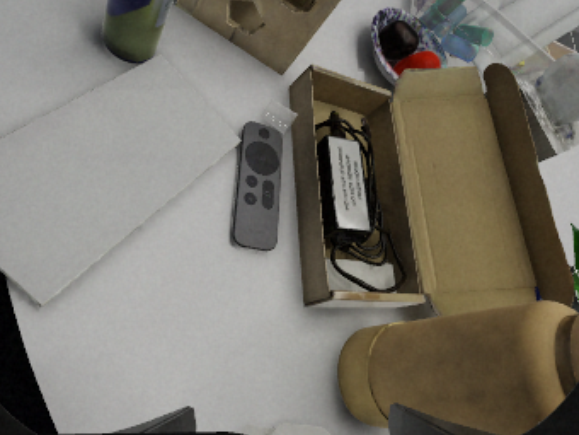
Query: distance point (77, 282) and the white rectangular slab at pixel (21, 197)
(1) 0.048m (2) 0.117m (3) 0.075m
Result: (3)
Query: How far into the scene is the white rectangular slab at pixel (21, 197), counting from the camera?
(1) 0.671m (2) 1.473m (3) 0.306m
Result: (3)
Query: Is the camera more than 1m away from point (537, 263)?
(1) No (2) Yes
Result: (1)
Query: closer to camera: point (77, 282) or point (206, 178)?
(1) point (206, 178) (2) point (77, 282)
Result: (2)
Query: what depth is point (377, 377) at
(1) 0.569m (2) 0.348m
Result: (2)
